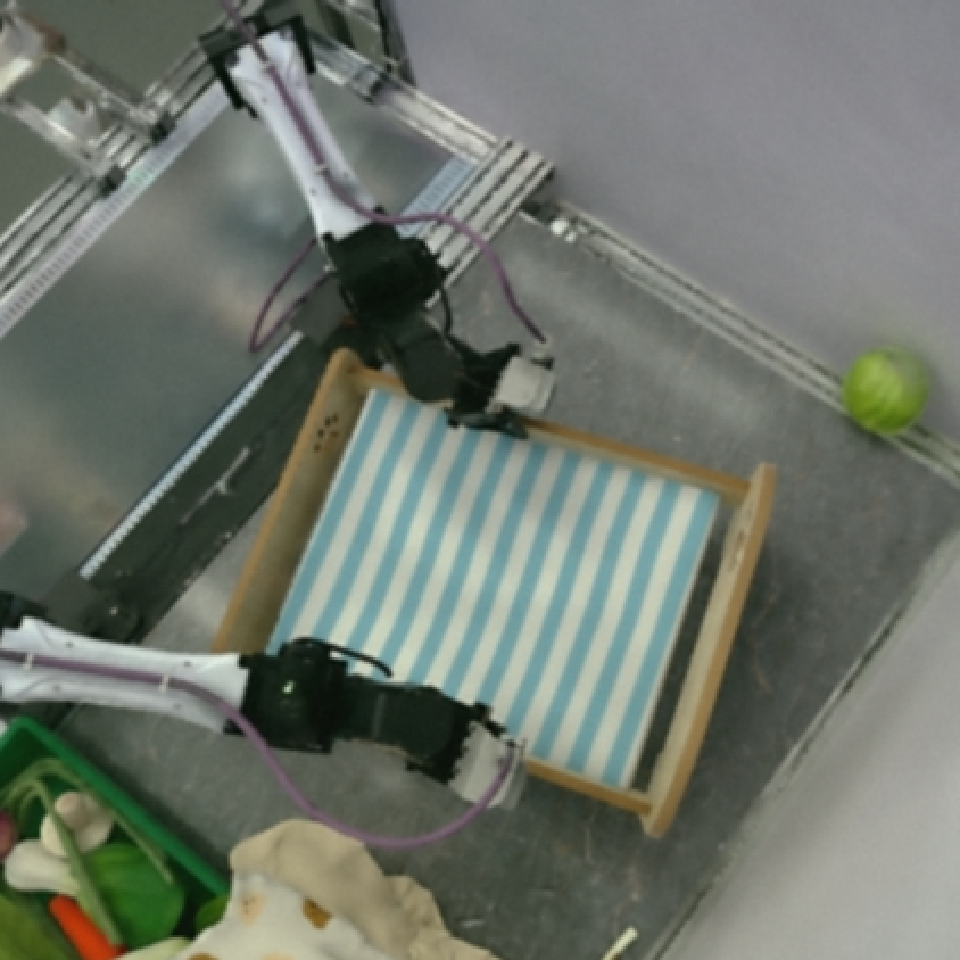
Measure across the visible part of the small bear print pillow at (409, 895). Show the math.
Physical span ≈ 8.3 cm
Endpoints: (385, 875), (443, 923)
Apparent span = √((443 − 385)² + (923 − 875)²) = 75 px
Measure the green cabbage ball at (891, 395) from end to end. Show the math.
Physical span ≈ 10.1 cm
Endpoints: (855, 359), (916, 420)
Apparent span = √((916 − 855)² + (420 − 359)²) = 86 px
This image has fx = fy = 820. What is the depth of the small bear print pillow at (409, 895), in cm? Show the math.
Depth = focal length × physical span ÷ apparent span = 820 × 8.3 ÷ 75 = 90.7 cm
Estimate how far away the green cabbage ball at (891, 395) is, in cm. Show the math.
Depth = focal length × physical span ÷ apparent span = 820 × 10.1 ÷ 86 = 96.3 cm
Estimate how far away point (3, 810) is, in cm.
94.6
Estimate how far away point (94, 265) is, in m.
1.180
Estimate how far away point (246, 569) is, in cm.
87.5
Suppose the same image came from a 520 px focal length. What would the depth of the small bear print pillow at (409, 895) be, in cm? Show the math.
Depth = focal length × physical span ÷ apparent span = 520 × 8.3 ÷ 75 = 57.5 cm
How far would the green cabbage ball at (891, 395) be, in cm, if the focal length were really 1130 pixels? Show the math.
Depth = focal length × physical span ÷ apparent span = 1130 × 10.1 ÷ 86 = 132.7 cm
